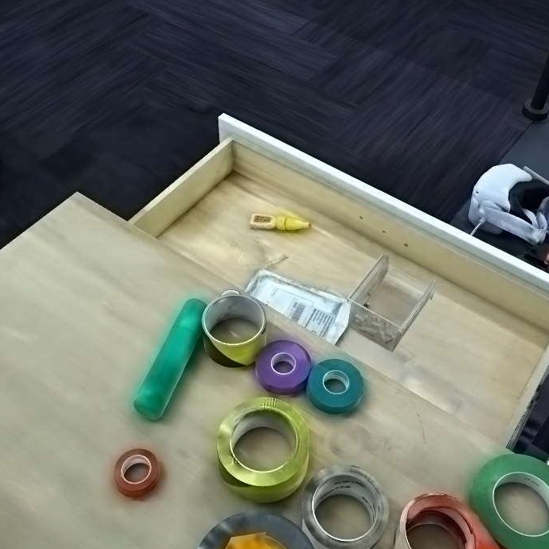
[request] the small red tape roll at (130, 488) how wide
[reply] About 5.4 cm.
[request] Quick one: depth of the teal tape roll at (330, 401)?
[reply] About 88.8 cm.
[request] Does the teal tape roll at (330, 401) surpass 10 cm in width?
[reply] No.
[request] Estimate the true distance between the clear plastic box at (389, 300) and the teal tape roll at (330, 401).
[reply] About 35.4 cm.
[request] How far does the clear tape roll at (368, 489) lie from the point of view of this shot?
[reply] About 79.0 cm.
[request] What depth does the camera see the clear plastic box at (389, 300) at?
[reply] About 120.7 cm.
